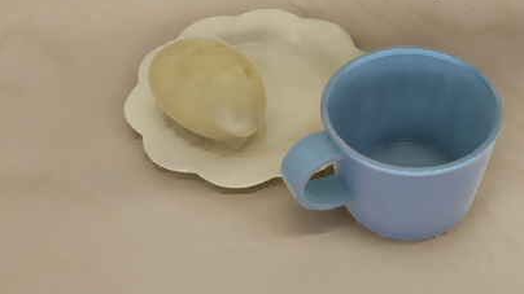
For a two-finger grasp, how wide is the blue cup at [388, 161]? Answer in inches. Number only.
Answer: 2.1
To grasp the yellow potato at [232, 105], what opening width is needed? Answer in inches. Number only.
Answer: 1.8
